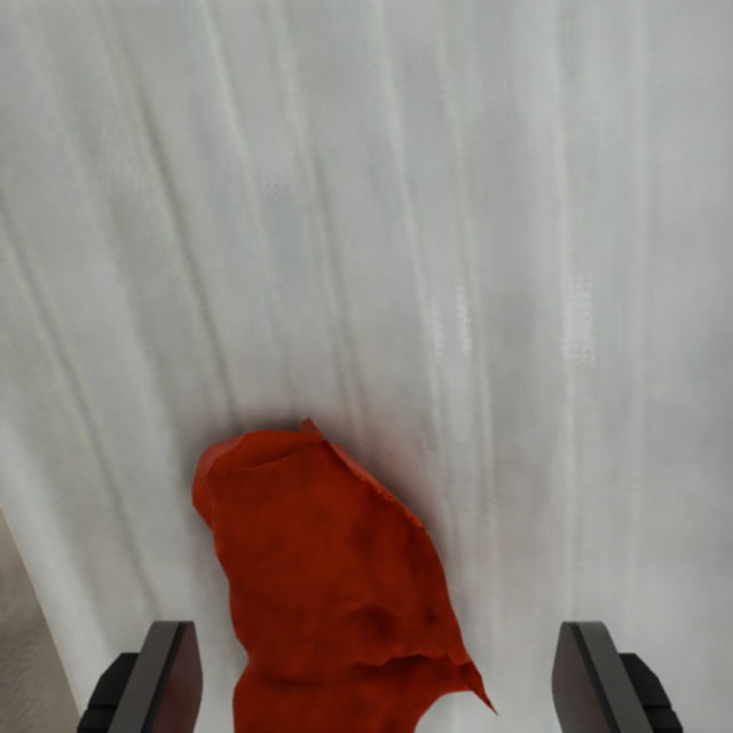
The spot at pixel 376,21 lies at roughly 0.102 m from the camera.
From the camera's viewpoint, the farther of the spot at pixel 365,268 and the spot at pixel 464,687 is the spot at pixel 464,687.
The distance from the camera to the red cloth at 328,589 is 0.119 m.
The segment joining the spot at pixel 464,687 and the red cloth at 328,589 has a length of 0.048 m.
Of the two, the spot at pixel 171,707 and the spot at pixel 396,432, the farther is the spot at pixel 396,432.
